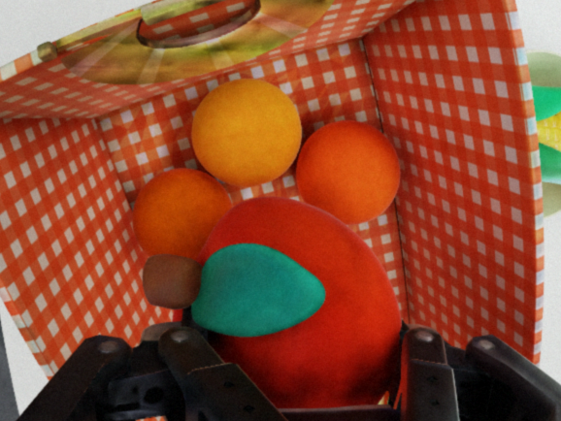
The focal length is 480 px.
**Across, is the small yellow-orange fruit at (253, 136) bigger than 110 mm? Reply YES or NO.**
NO

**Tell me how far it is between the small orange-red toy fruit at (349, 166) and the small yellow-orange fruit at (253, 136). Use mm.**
~40 mm

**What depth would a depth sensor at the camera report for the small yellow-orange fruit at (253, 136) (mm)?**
~174 mm

